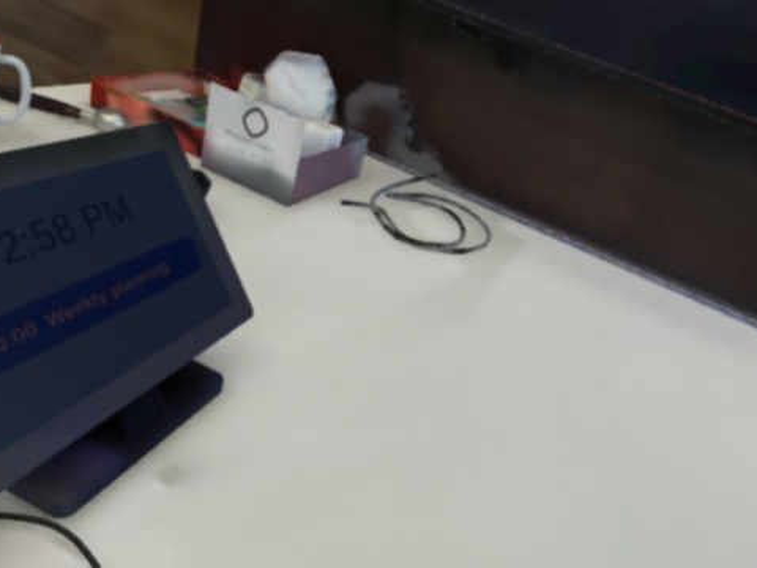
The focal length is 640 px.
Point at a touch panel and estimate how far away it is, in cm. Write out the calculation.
Position in the image: (141, 261)
Edges: (96, 134), (96, 495)
Size in pixels = 495 - 134 = 361 px
True size ~ 24.7 cm
Depth = focal length * true size / size in pixels = 640 * 24.7 / 361 = 43.8 cm
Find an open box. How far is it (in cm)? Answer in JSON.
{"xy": [331, 171], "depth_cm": 97.1}
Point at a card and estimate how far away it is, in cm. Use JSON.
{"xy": [246, 150], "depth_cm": 88.0}
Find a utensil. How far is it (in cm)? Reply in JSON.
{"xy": [114, 117], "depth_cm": 90.9}
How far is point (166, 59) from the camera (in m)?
1.64
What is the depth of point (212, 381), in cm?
52.7
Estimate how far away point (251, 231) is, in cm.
80.1
